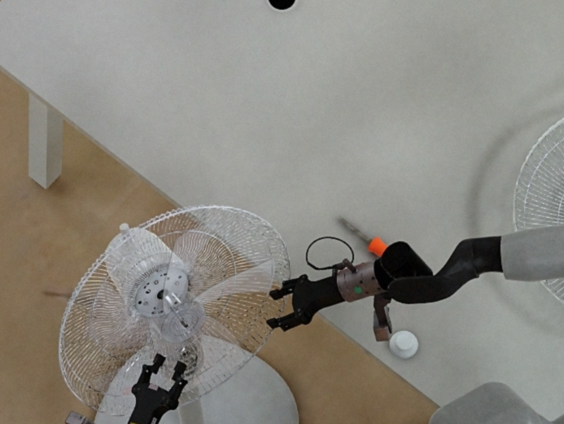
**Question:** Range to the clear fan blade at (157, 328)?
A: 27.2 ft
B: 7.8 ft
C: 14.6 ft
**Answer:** C: 14.6 ft

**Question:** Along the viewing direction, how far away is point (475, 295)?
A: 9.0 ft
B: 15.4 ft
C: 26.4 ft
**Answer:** B: 15.4 ft

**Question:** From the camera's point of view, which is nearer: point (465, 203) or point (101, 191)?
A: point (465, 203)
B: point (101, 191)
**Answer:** A: point (465, 203)

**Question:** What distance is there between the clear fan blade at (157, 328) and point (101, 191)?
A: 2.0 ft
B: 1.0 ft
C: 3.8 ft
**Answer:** C: 3.8 ft

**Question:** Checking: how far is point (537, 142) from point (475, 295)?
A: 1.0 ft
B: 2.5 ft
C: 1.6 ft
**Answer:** A: 1.0 ft

